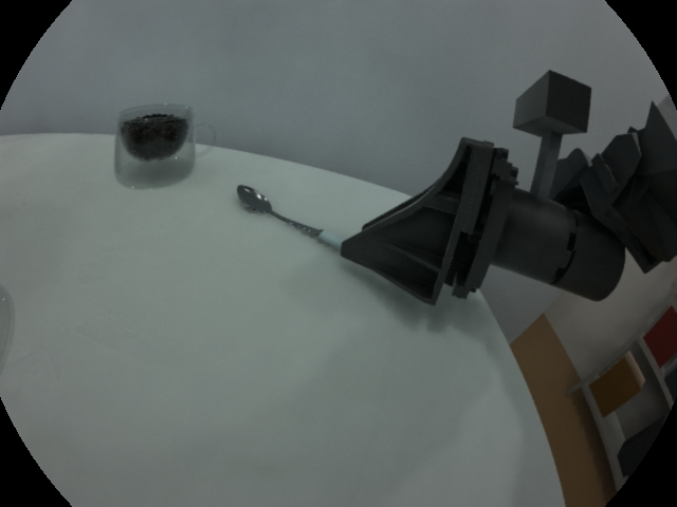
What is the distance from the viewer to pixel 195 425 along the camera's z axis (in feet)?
0.270

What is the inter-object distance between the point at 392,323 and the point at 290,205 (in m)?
0.156

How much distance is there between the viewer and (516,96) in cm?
31.0

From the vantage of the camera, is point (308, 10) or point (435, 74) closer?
point (308, 10)

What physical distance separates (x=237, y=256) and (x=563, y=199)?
0.257m

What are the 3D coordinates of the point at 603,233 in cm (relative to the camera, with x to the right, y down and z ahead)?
(17.2, -1.3, 9.9)

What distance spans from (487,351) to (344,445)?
0.471ft

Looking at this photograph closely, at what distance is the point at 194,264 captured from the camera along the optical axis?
0.506 ft

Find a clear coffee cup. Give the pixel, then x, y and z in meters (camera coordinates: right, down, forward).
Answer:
(139, 163), at (-0.185, -0.084, 0.174)

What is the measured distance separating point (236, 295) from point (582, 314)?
6.720 feet

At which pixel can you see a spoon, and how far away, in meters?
(248,193), 0.232 meters

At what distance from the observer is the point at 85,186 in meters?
0.167

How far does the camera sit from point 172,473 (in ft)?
0.198

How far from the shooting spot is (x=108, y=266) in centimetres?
12.2

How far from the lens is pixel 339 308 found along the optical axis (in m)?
0.167

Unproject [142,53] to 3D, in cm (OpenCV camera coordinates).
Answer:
(-31.4, -32.1, 22.5)

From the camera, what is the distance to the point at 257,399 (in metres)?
0.104

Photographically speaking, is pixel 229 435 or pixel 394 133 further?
pixel 394 133
